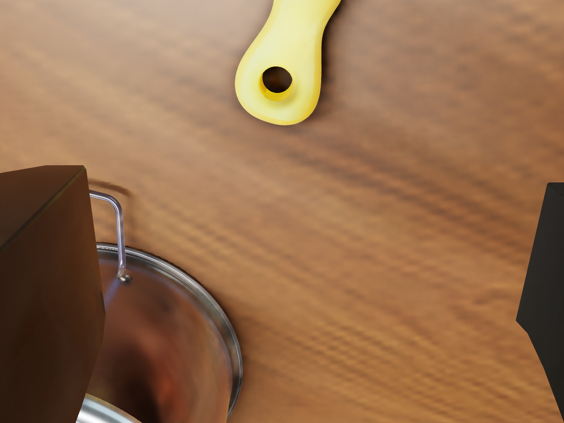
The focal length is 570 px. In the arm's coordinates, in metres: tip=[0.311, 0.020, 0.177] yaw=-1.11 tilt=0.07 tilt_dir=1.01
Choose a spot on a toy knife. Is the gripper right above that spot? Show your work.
Toy knife: at (304, 27)
Going straight down, the gripper lands at: (309, 97)
Error right in the picture ≈ -0.002 m
Error up in the picture ≈ 0.017 m
Picture right, in the arm's axes = (cos(yaw), sin(yaw)) = (cos(-1.11), sin(-1.11)) = (0.445, -0.896)
Picture up, in the arm's axes = (-sin(yaw), cos(yaw)) = (0.896, 0.445)
Move = error right · picture right + error up · picture up = -0.002 · (0.445, -0.896) + 0.017 · (0.896, 0.445) = (0.014, 0.009) m
Target = tip + move = (0.311, 0.020) + (0.014, 0.009) = (0.325, 0.029) m
Distance to move = √(0.014² + 0.009²) = 0.017 m
Lined up (within 0.02 m)? 0.017 < 0.02, so yes
